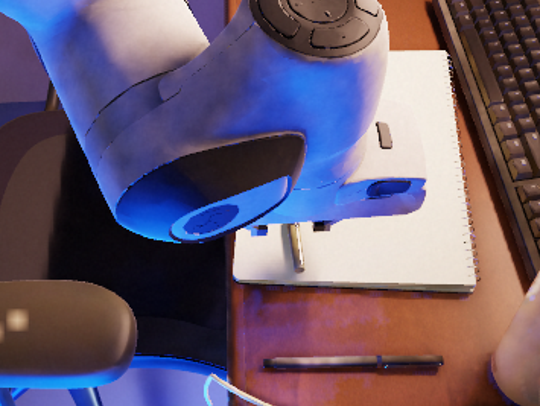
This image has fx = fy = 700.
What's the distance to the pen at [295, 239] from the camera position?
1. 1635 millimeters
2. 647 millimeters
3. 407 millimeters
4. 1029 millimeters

2

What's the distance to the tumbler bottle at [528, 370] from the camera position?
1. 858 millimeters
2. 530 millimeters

2

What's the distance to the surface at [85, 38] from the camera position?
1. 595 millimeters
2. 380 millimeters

2

